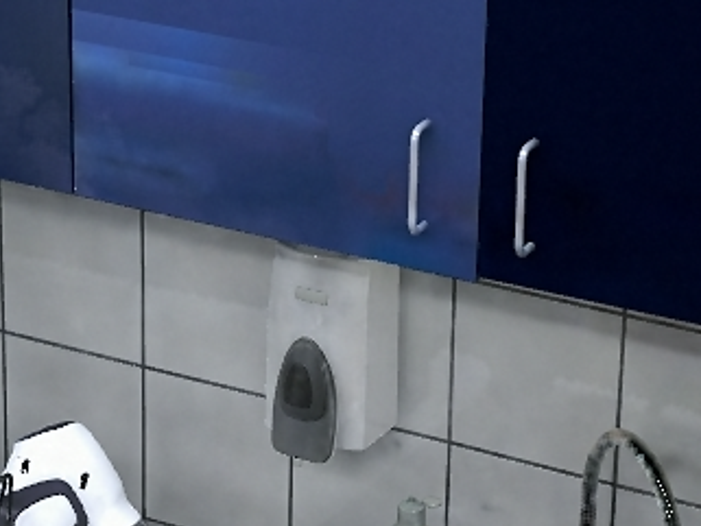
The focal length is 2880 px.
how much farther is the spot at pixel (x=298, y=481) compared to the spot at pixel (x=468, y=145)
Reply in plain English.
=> 2.3 ft, approximately.
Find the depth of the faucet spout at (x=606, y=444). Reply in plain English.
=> Looks like 9.9 ft.
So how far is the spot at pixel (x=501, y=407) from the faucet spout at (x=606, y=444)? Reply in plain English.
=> 0.7 ft
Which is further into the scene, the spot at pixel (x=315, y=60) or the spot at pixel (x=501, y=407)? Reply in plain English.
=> It's the spot at pixel (x=501, y=407).
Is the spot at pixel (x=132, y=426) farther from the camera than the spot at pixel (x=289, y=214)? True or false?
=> True
